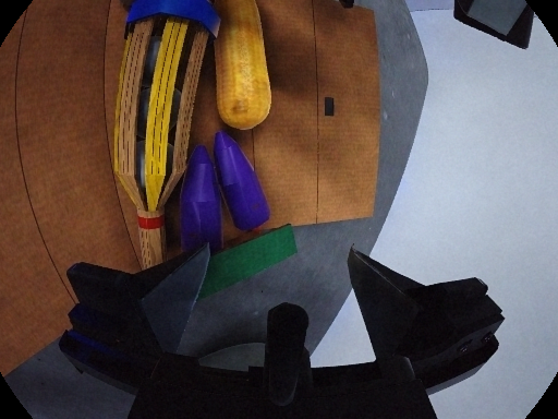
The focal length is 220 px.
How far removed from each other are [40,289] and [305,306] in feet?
1.18

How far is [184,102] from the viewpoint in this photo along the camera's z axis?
109mm

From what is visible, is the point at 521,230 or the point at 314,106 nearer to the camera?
the point at 314,106

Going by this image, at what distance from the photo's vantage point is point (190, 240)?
0.522 ft

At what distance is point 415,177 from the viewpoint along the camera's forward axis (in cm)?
47.3

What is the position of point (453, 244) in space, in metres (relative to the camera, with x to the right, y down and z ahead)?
(0.365, 0.074, 0.360)

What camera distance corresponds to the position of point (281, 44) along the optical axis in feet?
0.56

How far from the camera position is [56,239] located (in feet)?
0.29

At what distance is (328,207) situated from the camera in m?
0.24

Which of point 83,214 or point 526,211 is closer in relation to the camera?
point 83,214

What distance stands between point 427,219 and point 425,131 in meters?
0.26

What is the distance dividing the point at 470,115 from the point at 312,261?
590 mm

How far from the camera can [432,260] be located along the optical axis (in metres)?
0.38

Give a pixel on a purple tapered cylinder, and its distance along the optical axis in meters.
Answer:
[231,182], 0.170 meters

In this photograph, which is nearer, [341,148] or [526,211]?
[341,148]

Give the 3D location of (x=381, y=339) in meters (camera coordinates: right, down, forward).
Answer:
(0.048, 0.061, 0.084)

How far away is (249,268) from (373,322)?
95mm

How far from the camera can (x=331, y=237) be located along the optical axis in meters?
0.34
